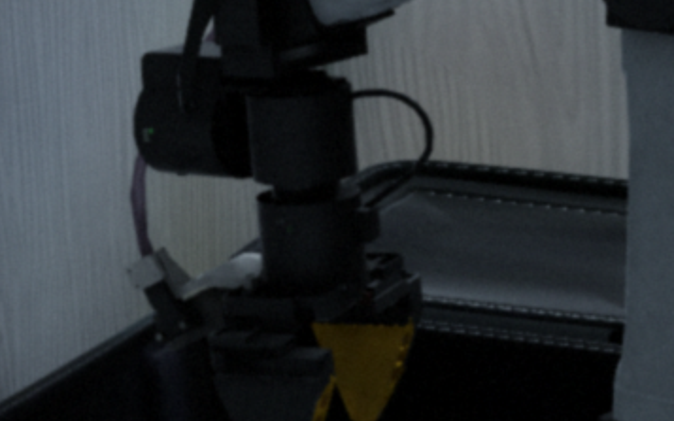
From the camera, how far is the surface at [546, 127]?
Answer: 2.18 m
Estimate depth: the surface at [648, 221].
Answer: 1.23 m
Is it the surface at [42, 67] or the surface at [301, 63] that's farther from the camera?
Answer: the surface at [42, 67]
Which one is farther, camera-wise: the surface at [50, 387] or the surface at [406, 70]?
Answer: the surface at [406, 70]
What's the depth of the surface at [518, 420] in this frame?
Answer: 1.60 m
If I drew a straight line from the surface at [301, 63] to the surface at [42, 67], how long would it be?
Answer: 0.52 m
